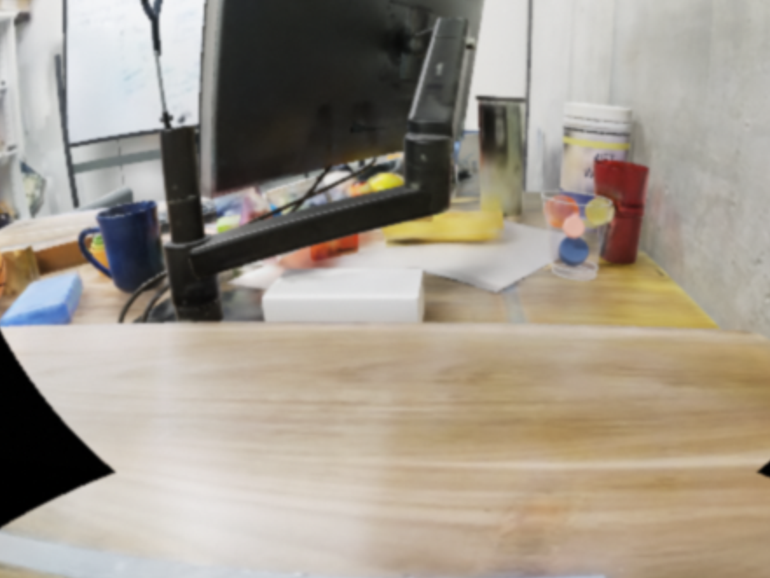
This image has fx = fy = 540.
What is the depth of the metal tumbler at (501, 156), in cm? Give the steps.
Real size ≈ 7.3 cm
Endpoints: (480, 156), (523, 156)
Apparent size = 523 − 480 = 43 px
Distance from the camera = focal length × real size ÷ apparent size = 540 × 7.3 ÷ 43 = 91.7 cm
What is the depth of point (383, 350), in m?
0.382
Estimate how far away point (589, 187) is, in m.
0.799
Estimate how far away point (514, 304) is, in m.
0.571
